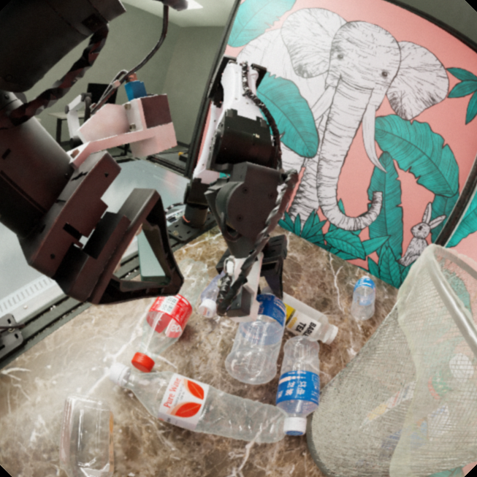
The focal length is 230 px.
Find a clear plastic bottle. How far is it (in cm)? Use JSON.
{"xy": [163, 333], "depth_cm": 28.5}
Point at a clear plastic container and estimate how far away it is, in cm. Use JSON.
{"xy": [87, 422], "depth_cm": 14.4}
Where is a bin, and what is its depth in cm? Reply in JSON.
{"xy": [318, 462], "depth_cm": 19.0}
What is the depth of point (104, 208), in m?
0.094
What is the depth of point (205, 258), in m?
0.536
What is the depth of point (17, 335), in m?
0.205
